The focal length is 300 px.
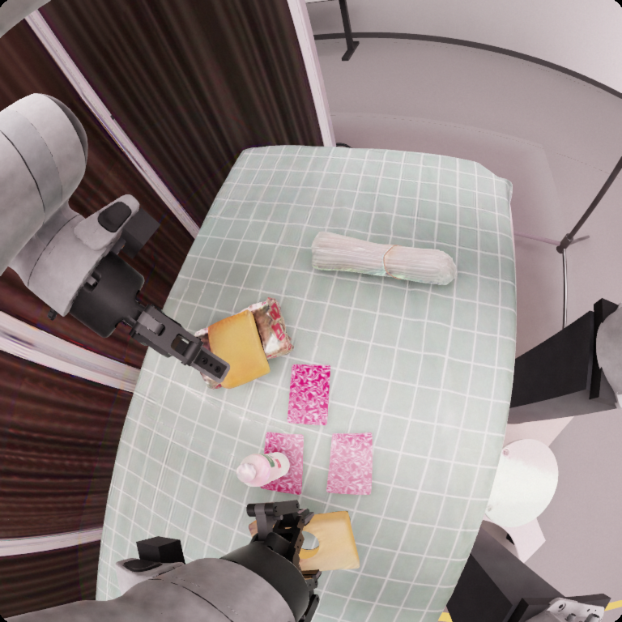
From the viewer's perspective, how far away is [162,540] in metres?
0.160

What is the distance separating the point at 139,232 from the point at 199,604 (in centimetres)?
26.9

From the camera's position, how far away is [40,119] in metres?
0.104

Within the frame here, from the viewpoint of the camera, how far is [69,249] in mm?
189

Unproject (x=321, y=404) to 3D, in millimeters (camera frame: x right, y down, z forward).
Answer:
(15, 130, 403)

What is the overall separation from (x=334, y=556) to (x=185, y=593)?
20.7cm

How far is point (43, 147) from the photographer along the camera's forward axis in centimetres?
11.2

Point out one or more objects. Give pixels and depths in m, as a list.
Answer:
- playing card [353, 480]: 0.354 m
- shiny packet [273, 347]: 0.416 m
- yellow sponge [247, 356]: 0.382 m

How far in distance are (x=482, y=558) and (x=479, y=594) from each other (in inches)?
4.71

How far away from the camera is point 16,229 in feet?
0.376

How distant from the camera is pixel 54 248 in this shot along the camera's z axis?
0.589 feet

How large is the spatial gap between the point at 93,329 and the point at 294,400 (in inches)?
11.01

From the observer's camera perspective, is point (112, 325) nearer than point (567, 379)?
Yes

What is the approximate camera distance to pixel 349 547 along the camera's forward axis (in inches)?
9.23

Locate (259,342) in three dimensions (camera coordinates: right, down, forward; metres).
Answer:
(-0.069, 0.042, 0.399)

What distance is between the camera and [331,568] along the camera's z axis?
228 millimetres

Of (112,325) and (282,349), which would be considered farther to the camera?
(282,349)

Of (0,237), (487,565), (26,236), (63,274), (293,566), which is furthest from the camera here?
(487,565)
